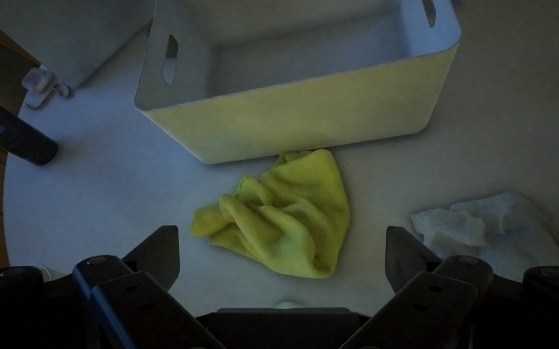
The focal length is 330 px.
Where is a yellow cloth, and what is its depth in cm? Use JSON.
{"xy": [261, 222], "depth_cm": 41.2}
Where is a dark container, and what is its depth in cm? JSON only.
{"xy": [25, 143], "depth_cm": 59.2}
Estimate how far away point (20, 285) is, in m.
0.078
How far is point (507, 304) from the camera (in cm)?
8.0
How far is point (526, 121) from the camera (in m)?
0.427
